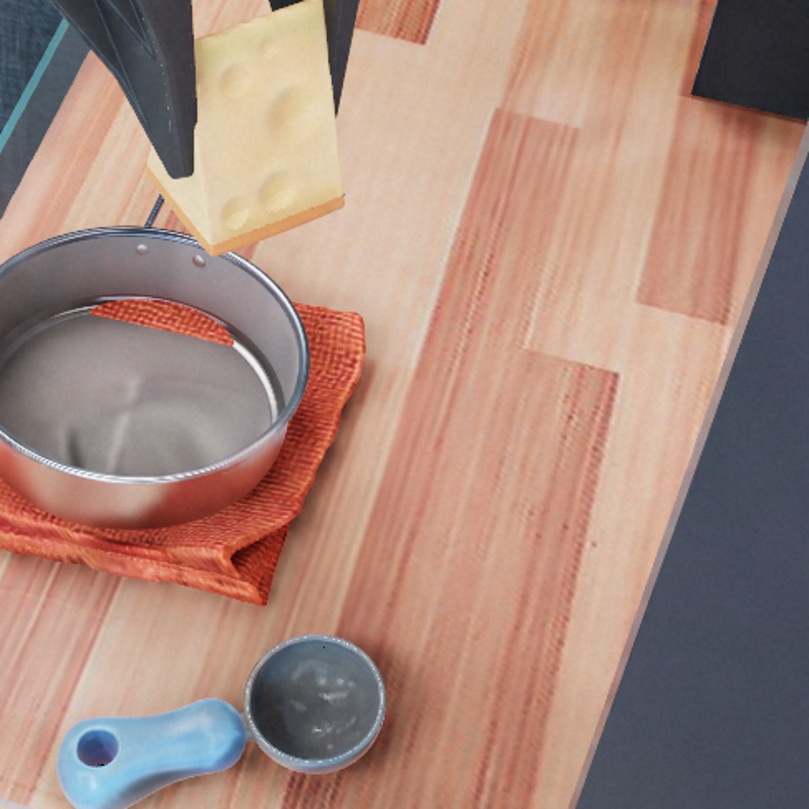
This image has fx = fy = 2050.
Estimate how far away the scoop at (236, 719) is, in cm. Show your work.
Actual size ≈ 8.5 cm
Edges: (58, 755), (384, 690)
Apparent size = √((384 − 58)² + (755 − 690)²) = 332 px
Depth = focal length × actual size ÷ apparent size = 2050 × 8.5 ÷ 332 = 52.5 cm
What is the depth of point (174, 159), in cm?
48.3
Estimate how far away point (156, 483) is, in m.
0.539
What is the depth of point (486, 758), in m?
0.531
